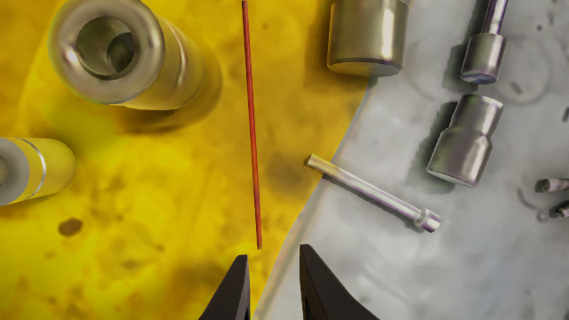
- claw alignment to the stepped metal cylinder: right by 0.073 metres, up by 0.014 metres
- finger-to-slim metal rod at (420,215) gap: 0.073 metres
- claw alignment to pixel (84,52): left by 0.050 metres, up by 0.061 metres
- the red straw offset from gripper (L/R): left by 0.006 metres
- TCP delta to pixel (391,108): right by 0.053 metres, up by 0.027 metres, forward by 0.061 metres
- the red straw distance along gripper axis: 0.044 metres
